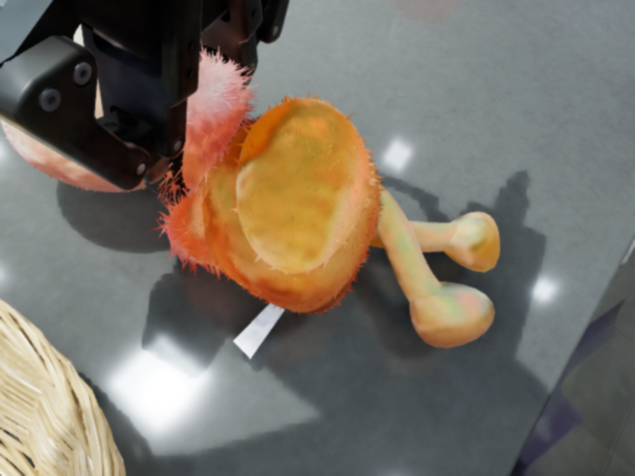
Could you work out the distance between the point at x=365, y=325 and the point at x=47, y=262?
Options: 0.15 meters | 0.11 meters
0.15 meters
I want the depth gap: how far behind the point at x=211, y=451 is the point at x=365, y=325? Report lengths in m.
0.03 meters
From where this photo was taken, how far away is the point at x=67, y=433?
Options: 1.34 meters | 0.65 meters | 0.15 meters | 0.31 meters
0.15 meters
